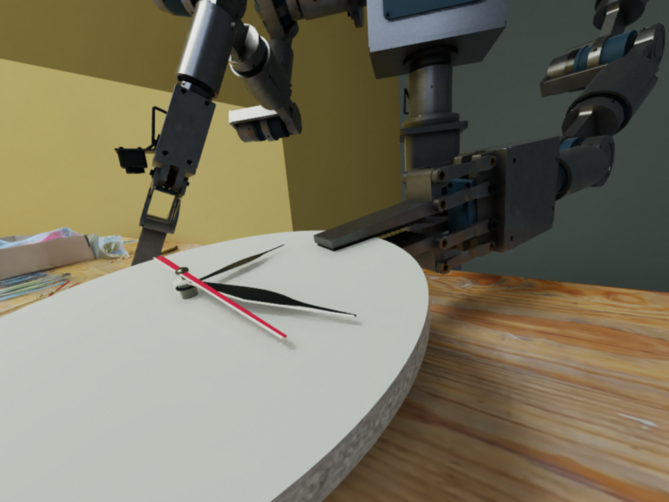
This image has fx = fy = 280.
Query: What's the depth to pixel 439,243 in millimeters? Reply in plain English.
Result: Pixel 439,243 sits about 191 mm away.
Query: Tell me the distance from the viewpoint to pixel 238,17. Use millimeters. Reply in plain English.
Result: Roughly 347 mm.
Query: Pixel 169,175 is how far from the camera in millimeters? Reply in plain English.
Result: Somewhere near 309 mm.
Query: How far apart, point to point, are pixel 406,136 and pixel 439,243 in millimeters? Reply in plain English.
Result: 559 mm
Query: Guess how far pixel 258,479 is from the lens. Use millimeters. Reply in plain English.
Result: Roughly 47 mm from the viewpoint.
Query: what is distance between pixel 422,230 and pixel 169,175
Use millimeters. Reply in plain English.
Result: The distance is about 274 mm.
